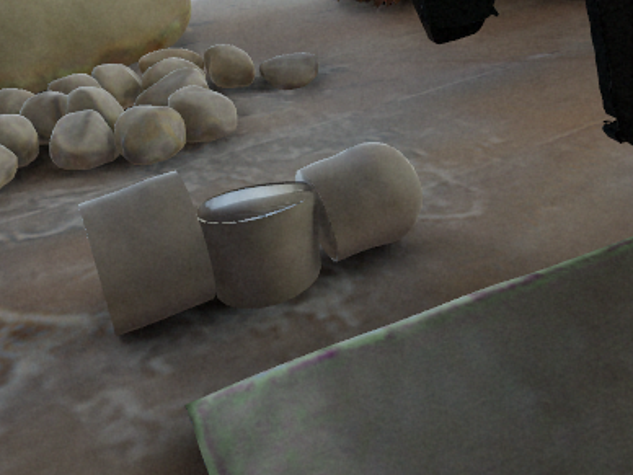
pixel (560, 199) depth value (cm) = 22.1
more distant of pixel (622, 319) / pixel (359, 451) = pixel (622, 319)
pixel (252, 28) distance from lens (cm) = 48.6
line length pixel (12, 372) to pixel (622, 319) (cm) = 13.9
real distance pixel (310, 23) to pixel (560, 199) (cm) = 29.6
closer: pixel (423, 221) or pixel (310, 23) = pixel (423, 221)
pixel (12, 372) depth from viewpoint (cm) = 17.5
